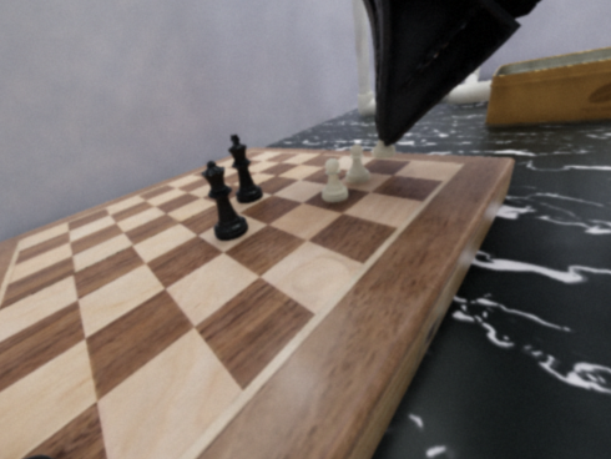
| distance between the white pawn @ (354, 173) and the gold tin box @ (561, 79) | 27.9 cm |
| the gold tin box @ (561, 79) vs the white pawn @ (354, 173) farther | The gold tin box |
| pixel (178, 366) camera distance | 7.3 cm |
